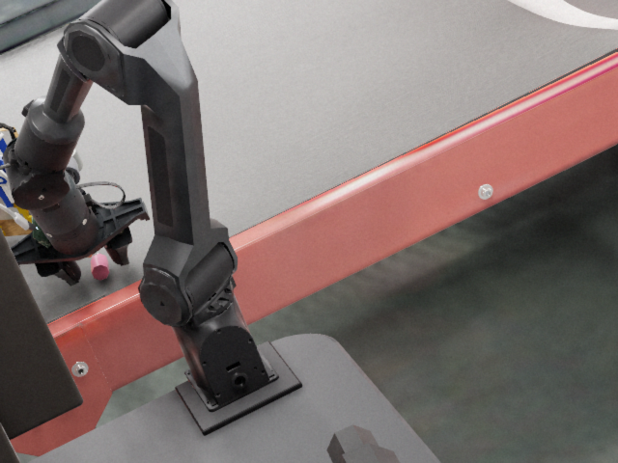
Operator: The point at <395, 22> is it farther from camera than the point at <456, 151>?
1: Yes 2: No
Robot: 1
Operator: please estimate depth for the point at <445, 267>
1: 3.3 m 2: 6.1 m
Robot: 1
Operator: Is it more than 4 m from the camera to the peg at <101, 266>?
1: No 2: Yes
Robot: 1
Operator: From the camera, how far is the point at <514, 122>?
1: 9.0 m 2: 3.3 m 3: 5.5 m 4: 2.0 m
Robot: 4
Operator: Range to the point at <494, 18>?
1: 1.3 m 2: 2.3 m 3: 3.9 m
Robot: 2
Operator: What is the true 3D distance from the peg at <101, 266> to the point at <514, 122>?
1: 0.8 m 2: 0.5 m
Robot: 2
